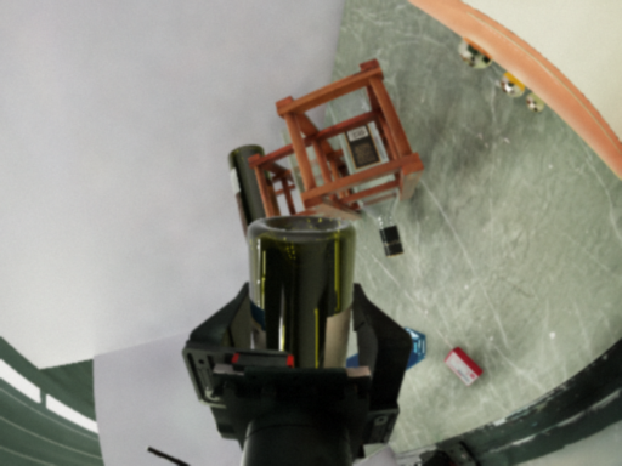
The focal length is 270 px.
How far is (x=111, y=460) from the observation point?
0.469 m

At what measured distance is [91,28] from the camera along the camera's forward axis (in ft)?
0.871

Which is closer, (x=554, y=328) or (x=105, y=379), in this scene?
(x=554, y=328)

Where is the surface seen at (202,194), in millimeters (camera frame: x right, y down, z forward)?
(-260, -91, 612)

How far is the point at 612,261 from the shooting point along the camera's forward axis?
0.166 metres

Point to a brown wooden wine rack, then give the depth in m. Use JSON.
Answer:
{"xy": [382, 114], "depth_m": 0.346}

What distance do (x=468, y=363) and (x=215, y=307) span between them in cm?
82.8

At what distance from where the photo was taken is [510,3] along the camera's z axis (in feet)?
0.181

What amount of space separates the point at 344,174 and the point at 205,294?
609 mm

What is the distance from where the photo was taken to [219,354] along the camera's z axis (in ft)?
0.417

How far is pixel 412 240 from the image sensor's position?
467mm

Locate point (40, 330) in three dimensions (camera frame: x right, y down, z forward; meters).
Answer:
(-0.933, 0.338, 0.563)

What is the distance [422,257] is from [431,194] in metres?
0.115

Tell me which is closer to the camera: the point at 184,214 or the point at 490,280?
the point at 490,280

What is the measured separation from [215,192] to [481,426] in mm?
772

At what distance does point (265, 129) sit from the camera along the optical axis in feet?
1.920

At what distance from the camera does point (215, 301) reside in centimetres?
90.4

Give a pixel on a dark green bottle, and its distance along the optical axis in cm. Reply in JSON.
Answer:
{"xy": [294, 306], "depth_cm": 15.7}

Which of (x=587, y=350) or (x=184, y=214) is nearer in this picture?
(x=587, y=350)
